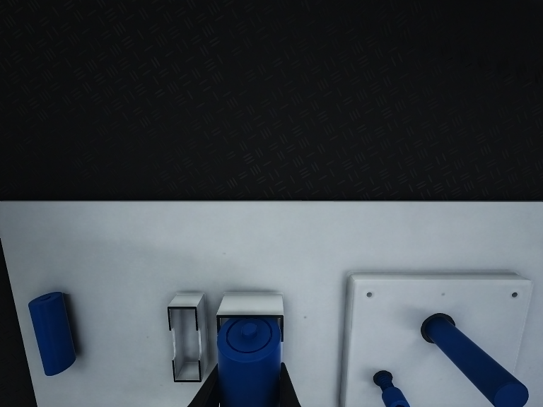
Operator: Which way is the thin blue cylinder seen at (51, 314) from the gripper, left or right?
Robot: Left
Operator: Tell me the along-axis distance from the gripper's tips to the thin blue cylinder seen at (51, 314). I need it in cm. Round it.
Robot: Approx. 1 cm
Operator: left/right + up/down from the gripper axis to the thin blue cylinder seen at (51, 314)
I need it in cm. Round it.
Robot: Left by 13 cm / up by 3 cm
